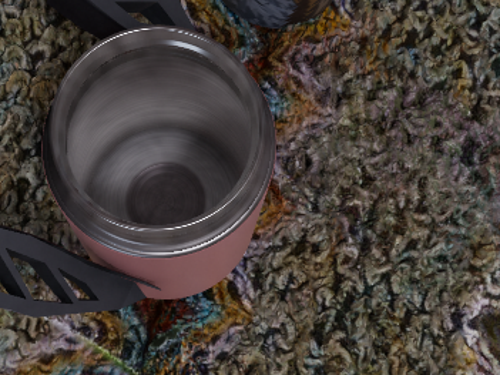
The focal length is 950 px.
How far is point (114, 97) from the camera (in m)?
0.305
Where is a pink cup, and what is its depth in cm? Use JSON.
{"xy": [190, 120], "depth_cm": 34.0}
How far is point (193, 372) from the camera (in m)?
0.353
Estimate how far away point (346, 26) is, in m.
0.404
